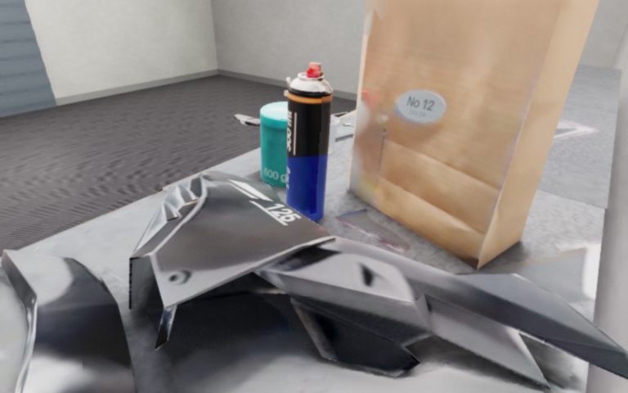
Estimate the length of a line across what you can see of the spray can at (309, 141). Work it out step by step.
Physical span: about 5.9 cm
Edge pixels: (287, 141), (328, 142)
Span in the image = sqrt((328 - 287)^2 + (142 - 141)^2) = 41 px
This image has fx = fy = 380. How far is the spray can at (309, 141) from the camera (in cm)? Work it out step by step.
Distance = focal length * physical span / span in the image = 380 * 5.9 / 41 = 54.7 cm
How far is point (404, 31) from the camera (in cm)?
49.1
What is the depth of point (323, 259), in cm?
38.9
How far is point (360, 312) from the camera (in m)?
0.36
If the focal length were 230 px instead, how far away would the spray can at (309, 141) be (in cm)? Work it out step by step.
Distance = focal length * physical span / span in the image = 230 * 5.9 / 41 = 33.1 cm
